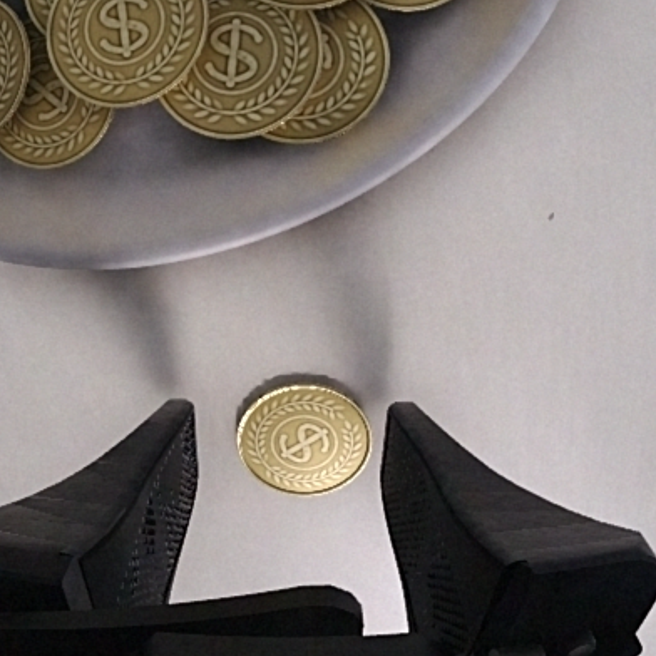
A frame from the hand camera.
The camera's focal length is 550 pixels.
For pixel (561, 598) versus pixel (476, 337), the deeper object is pixel (476, 337).
The range from the camera to pixel (506, 603) is 5.6 cm.
From the look of it, pixel (563, 400) is 13.7 cm from the camera.
From the viewpoint, pixel (86, 457) is farther than pixel (636, 169) by approximately 2.6 cm.
Pixel (41, 434) sits 13.7 cm from the camera.
